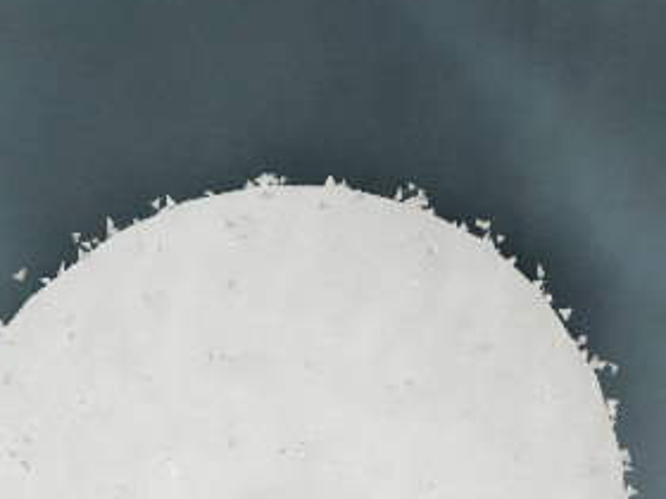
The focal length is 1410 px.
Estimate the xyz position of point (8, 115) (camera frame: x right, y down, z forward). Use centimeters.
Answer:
(-3.0, -1.2, 13.2)

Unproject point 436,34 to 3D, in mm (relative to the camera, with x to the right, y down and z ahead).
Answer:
(9, -19, 127)

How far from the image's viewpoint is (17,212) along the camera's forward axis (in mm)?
135

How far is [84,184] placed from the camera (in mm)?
134

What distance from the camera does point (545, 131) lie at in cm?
12.9

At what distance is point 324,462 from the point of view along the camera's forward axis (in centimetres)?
8.9

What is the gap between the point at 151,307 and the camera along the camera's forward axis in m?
0.097

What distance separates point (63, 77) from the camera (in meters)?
0.131

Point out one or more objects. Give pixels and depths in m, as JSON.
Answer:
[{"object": "white pompom", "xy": [388, 445], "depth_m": 0.090}]

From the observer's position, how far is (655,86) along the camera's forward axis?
12.7 centimetres

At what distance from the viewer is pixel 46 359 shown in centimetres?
9.9
